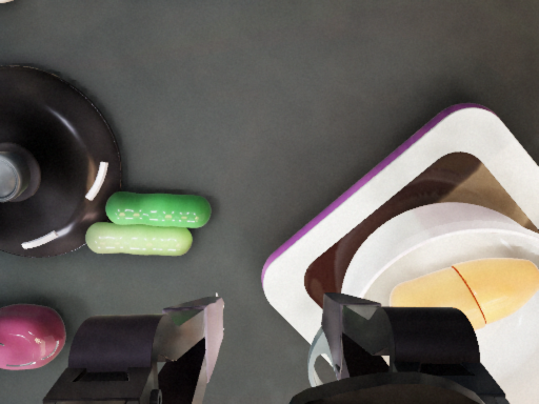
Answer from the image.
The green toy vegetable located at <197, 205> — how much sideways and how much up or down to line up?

left by 4.2 centimeters, then up by 1.9 centimeters

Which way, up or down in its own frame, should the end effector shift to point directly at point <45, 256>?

down

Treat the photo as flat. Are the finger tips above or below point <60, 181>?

below

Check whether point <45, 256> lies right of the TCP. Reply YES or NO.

NO

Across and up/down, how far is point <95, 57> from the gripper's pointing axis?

left by 9.7 centimeters, then up by 10.2 centimeters

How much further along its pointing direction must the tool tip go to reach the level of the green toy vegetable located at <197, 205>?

12.1 centimeters

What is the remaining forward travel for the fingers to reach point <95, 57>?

12.5 centimeters

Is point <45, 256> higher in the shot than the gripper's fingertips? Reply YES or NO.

YES

